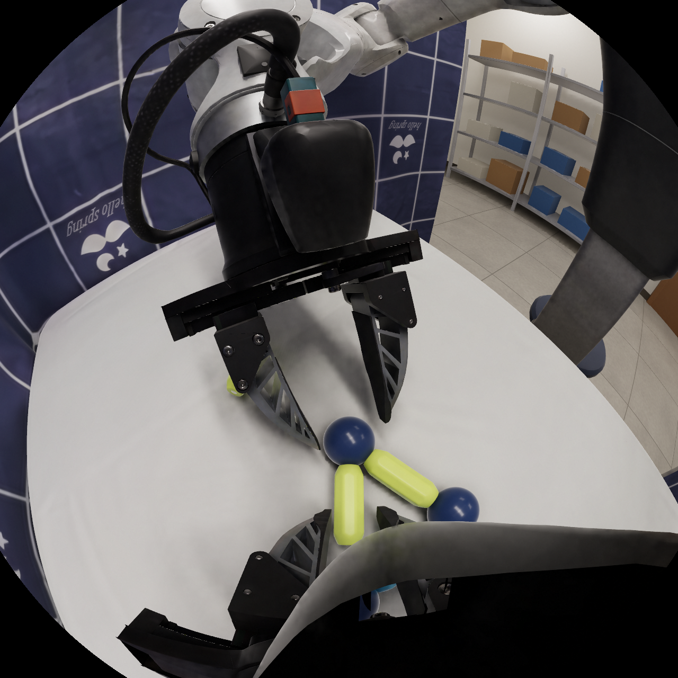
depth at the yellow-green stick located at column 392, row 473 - 0.153 m
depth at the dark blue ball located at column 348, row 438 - 0.160 m
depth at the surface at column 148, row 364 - 0.230 m
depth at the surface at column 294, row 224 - 0.074 m
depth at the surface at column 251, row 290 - 0.130 m
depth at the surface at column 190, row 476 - 0.169 m
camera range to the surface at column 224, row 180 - 0.101 m
